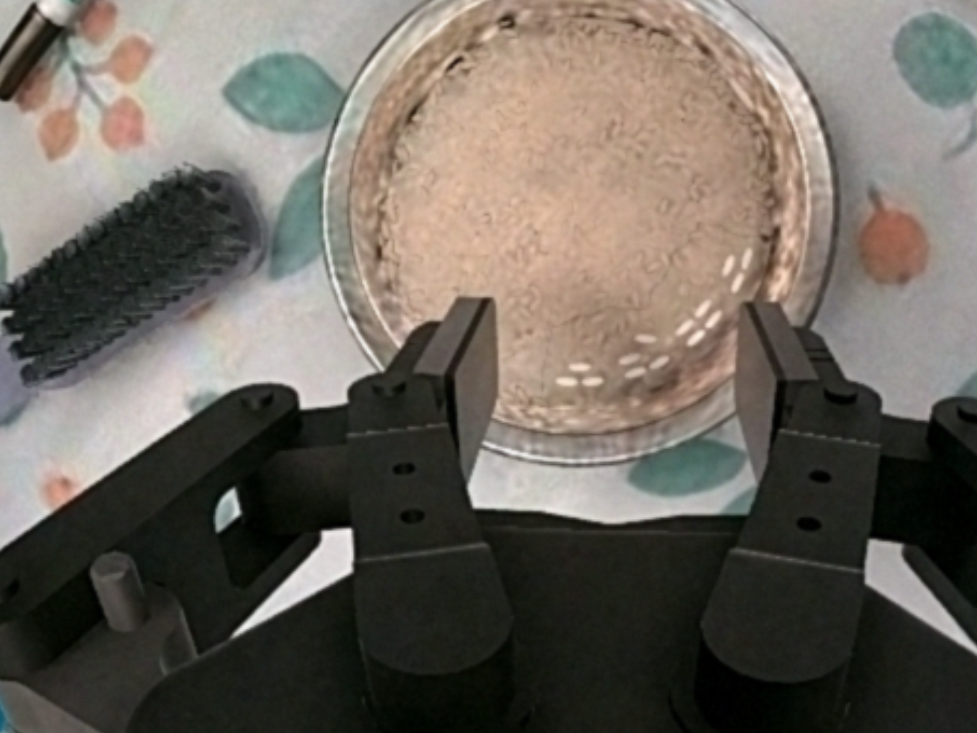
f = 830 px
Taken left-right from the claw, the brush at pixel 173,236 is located 5.1 inches left.
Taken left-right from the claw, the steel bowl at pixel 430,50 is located 2.0 inches left.
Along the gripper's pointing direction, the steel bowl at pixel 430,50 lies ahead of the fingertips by 3.1 inches.
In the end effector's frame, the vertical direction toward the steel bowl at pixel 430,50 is up.
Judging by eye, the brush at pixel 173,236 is 8.7 inches from the camera.
